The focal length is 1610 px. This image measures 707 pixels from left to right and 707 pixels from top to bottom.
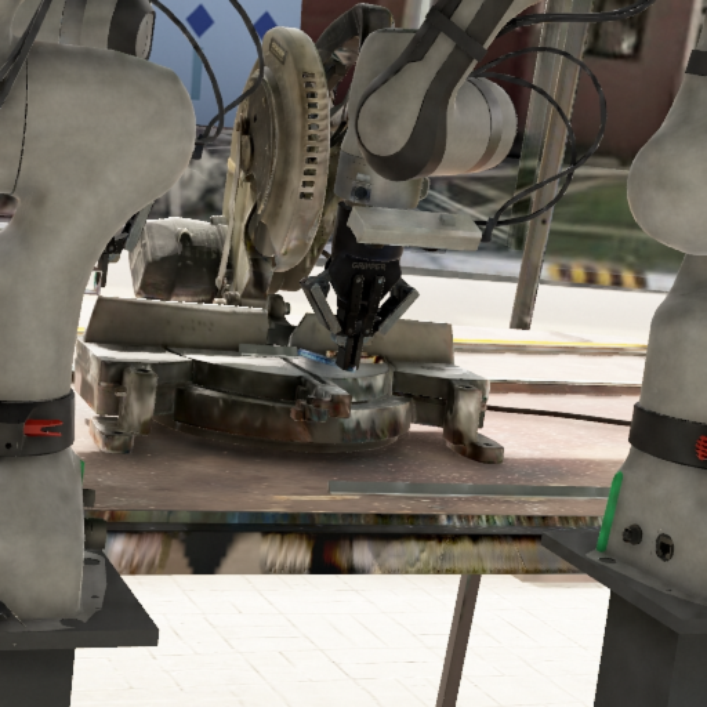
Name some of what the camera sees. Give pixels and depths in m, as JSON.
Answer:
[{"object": "black power cord", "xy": [492, 408], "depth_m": 2.069}, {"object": "long silver metal strip", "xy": [548, 492], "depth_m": 1.663}]

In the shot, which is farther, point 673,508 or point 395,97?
point 395,97

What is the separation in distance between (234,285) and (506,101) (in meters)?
0.495

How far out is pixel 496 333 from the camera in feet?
9.263

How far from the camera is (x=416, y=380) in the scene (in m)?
1.809

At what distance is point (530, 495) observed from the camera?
1.653 m

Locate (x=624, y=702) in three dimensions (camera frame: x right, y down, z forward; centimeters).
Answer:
(23.4, 30.1, 139.5)

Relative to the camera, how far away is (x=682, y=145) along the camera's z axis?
4.170ft

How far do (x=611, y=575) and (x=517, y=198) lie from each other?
44.1 cm

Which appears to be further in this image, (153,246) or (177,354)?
(153,246)

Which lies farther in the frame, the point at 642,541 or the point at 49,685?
the point at 642,541

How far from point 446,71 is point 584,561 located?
45.6cm

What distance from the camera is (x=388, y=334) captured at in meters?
1.878

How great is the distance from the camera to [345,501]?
1550 millimetres

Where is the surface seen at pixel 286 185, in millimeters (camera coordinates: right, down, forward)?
(-73, -184, 1772)

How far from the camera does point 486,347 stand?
2579 mm

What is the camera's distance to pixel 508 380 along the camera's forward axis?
2.246m

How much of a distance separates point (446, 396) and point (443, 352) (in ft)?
0.372
